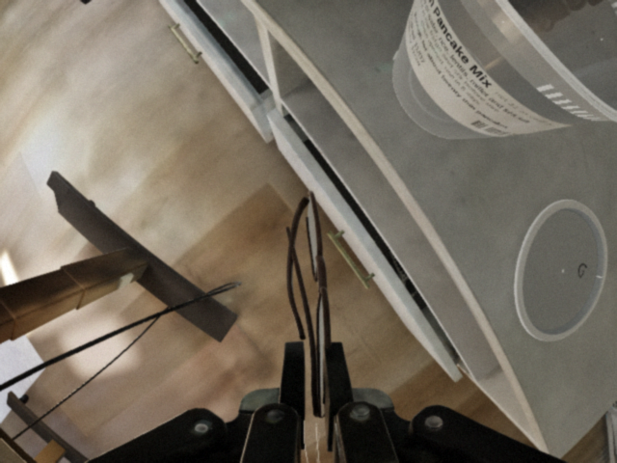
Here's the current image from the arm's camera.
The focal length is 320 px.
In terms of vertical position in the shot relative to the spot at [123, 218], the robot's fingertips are further down.
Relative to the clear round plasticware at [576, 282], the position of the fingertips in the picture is lower.
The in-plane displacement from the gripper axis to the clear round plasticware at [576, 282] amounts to 228 mm right and 11 mm down.
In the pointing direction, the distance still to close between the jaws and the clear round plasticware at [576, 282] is 88 mm.
